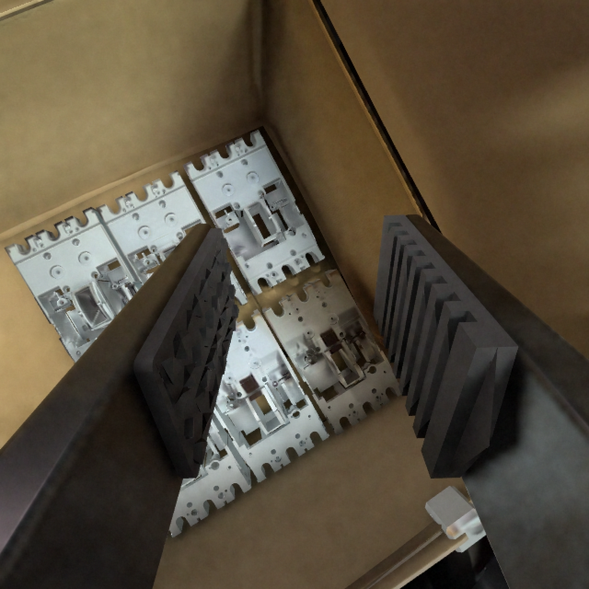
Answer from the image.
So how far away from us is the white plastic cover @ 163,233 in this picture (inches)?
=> approximately 11.0 inches
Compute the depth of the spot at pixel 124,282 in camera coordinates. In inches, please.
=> approximately 11.3 inches
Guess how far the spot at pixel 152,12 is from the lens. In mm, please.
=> approximately 166 millimeters
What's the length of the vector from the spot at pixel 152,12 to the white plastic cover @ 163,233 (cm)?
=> approximately 15.2 centimeters
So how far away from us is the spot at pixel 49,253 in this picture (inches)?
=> approximately 10.5 inches
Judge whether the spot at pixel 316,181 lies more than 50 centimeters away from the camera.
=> no
